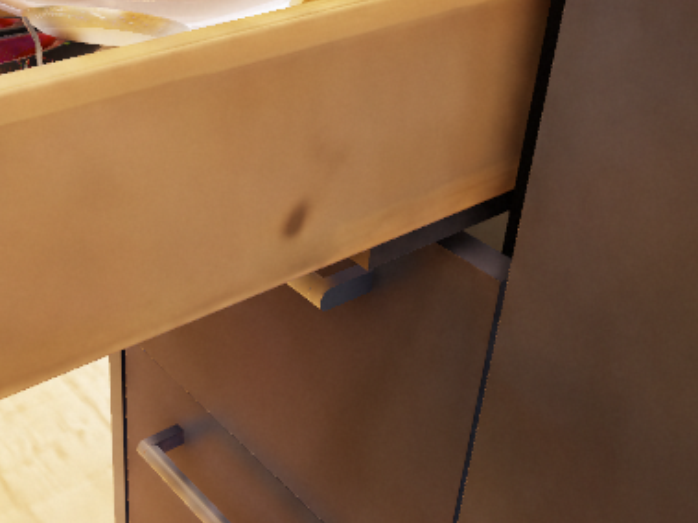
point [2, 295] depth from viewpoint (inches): 12.1
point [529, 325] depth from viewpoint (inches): 17.7
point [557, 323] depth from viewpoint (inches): 17.2
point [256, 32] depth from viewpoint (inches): 13.0
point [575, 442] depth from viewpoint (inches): 17.8
